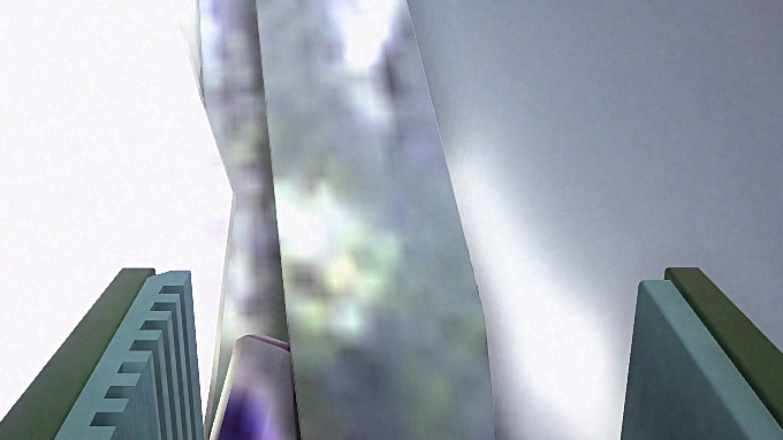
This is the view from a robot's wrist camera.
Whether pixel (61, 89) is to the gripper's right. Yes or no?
no
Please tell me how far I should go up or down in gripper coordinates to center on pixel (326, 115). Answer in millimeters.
up by 17 mm
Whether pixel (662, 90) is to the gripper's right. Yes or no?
yes
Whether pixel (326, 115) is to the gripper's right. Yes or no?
no
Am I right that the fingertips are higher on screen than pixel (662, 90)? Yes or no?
no
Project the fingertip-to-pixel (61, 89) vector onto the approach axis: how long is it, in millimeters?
about 62 mm
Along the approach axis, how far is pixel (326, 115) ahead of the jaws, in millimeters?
about 48 mm
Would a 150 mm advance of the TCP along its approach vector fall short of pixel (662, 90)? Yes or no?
no
